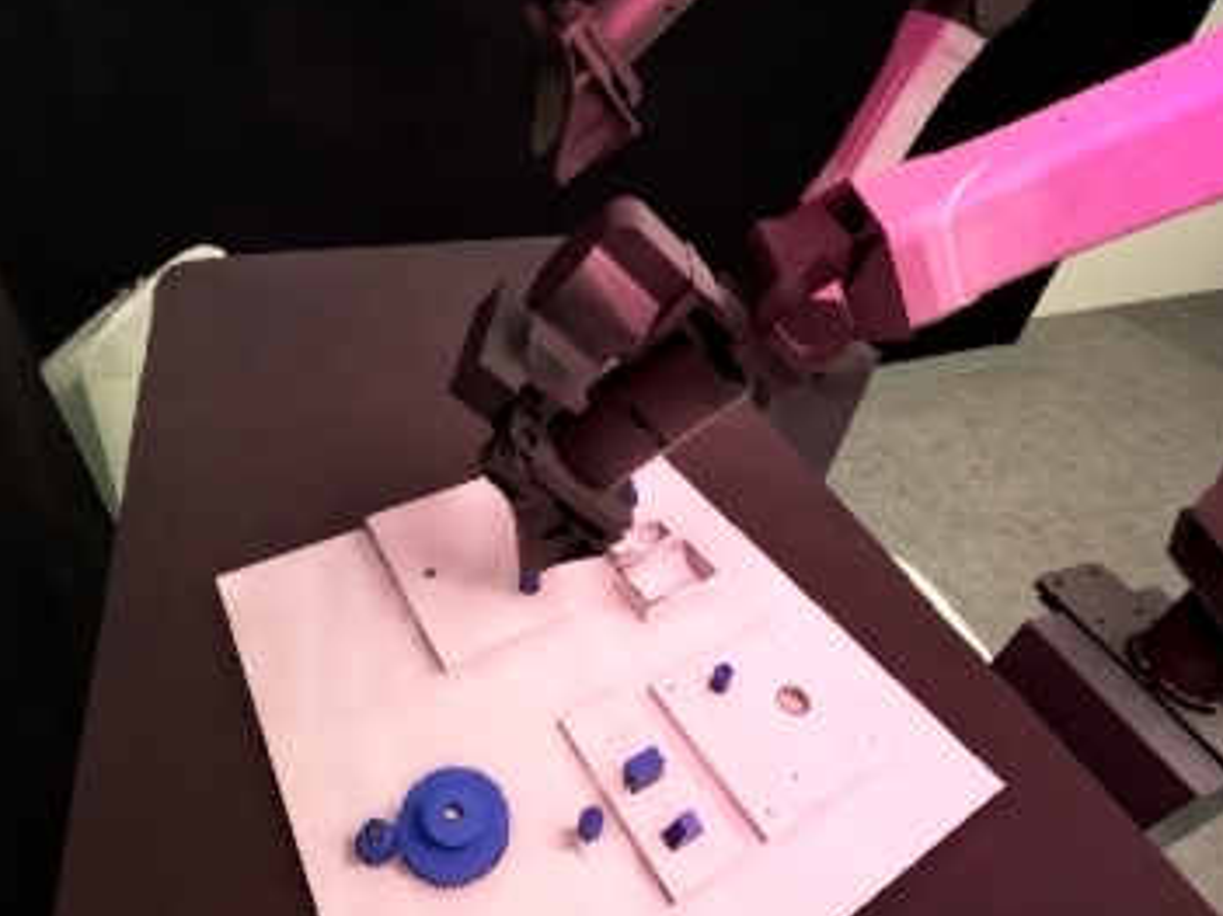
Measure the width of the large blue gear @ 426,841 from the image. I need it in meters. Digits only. 0.060
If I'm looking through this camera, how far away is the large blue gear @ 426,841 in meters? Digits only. 0.376
